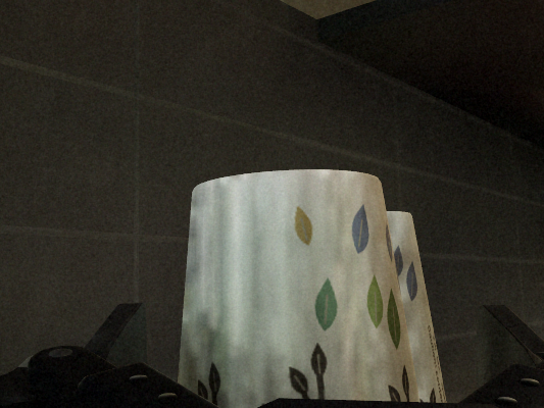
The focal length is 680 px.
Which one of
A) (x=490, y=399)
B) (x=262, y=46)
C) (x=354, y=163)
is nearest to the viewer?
(x=490, y=399)

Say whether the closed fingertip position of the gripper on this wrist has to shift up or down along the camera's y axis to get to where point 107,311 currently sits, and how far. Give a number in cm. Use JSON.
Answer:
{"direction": "down", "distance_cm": 4.0}

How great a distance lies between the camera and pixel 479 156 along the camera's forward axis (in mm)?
1016

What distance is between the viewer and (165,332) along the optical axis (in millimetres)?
501

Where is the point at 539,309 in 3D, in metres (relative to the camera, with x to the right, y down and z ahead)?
(0.456, 0.180, 1.158)

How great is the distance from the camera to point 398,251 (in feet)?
0.864

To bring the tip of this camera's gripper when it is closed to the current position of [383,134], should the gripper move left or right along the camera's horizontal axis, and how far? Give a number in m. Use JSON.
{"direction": "right", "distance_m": 0.119}

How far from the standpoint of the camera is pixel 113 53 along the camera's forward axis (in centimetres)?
49.0

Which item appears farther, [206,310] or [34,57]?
[34,57]

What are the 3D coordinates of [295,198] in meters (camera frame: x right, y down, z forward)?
(0.006, -0.002, 0.184)

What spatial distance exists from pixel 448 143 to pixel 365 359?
0.795 m

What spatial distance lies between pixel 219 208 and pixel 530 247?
42.05 inches

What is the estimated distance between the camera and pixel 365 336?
0.180 metres

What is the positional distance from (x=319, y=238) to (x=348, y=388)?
39 millimetres

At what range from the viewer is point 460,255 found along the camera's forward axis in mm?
926

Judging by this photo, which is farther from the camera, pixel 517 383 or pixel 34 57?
pixel 34 57

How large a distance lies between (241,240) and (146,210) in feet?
1.067

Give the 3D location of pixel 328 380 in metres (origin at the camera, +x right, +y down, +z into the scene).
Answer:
(0.014, 0.045, 0.173)

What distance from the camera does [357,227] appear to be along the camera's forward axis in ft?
0.615

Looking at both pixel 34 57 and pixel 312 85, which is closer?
pixel 34 57

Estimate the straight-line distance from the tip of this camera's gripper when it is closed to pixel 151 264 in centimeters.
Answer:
32.5

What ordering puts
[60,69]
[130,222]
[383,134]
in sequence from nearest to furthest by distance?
[60,69]
[130,222]
[383,134]

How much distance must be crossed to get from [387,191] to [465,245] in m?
0.222

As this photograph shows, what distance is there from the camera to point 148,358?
1.594 ft

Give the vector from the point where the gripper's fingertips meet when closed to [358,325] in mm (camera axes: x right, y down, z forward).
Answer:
(12, 0, -8)

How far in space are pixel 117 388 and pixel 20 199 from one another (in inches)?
13.55

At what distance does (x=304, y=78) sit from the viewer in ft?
2.217
